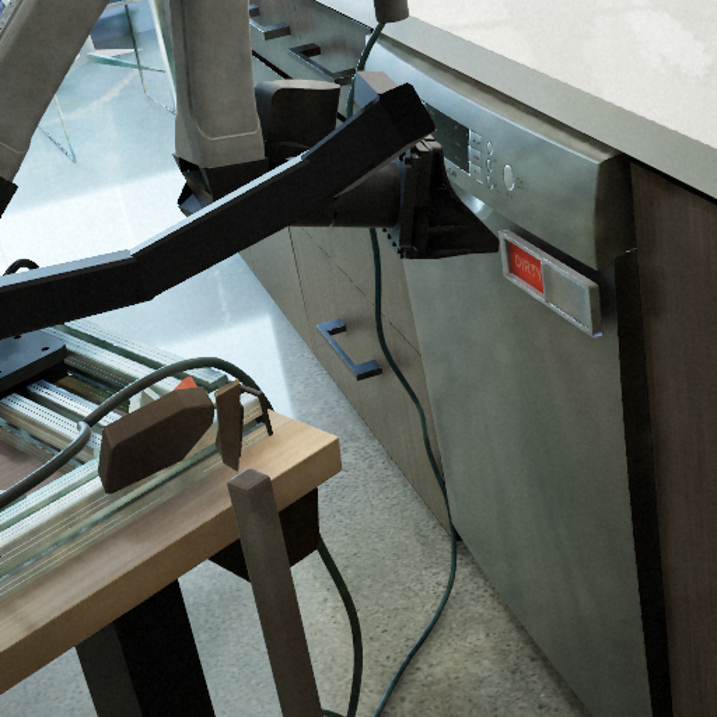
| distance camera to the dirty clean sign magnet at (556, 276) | 1.13 meters |
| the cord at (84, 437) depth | 0.81 meters |
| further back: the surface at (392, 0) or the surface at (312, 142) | the surface at (312, 142) |
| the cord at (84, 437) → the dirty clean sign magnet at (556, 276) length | 0.49 meters |
